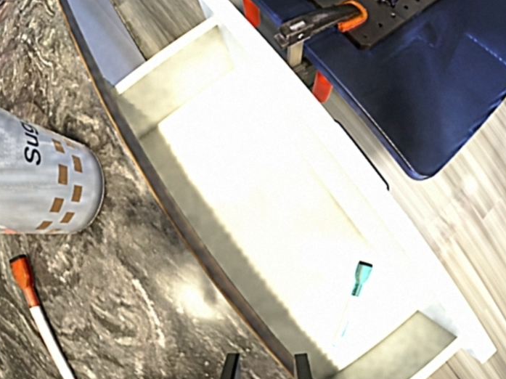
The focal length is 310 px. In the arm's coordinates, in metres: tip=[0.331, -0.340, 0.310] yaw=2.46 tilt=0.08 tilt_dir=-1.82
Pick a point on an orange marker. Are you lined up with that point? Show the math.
Orange marker: at (49, 337)
Spot straight below the gripper: (276, 282)
Error right in the picture ≈ -0.182 m
Error up in the picture ≈ -0.029 m
Picture right, in the arm's axes = (cos(yaw), sin(yaw)) = (cos(2.46), sin(2.46)) = (-0.777, 0.630)
Picture up, in the arm's axes = (-sin(yaw), cos(yaw)) = (-0.630, -0.777)
Move = error right × picture right + error up × picture up = -0.182 × (-0.777, 0.630) + (-0.029) × (-0.630, -0.777) = (0.160, -0.092) m
Target = tip + move = (0.331, -0.340) + (0.160, -0.092) = (0.491, -0.432) m
Distance to move = √(0.160² + (-0.092)²) = 0.185 m
Lined up (within 0.02 m)? 0.185 ≥ 0.02, so no
